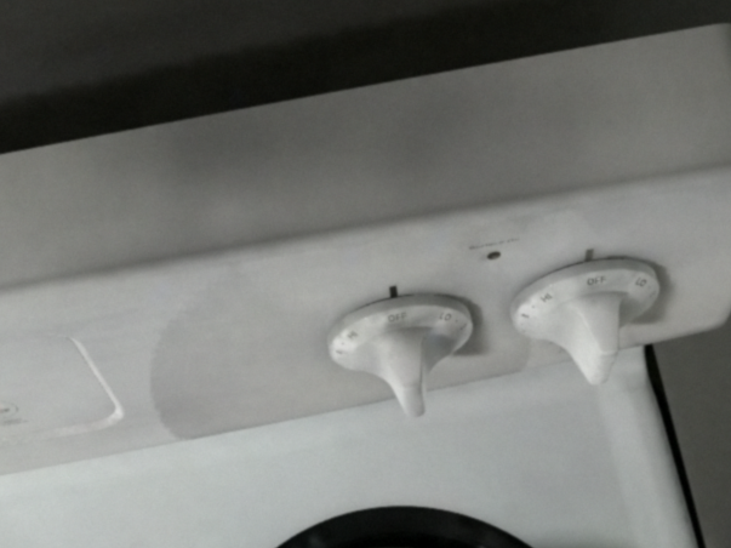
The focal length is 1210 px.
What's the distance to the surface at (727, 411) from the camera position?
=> 0.677 meters
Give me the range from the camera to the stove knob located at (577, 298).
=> 0.460 meters
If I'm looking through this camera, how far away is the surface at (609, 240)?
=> 0.449 meters
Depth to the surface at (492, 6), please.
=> 0.496 meters
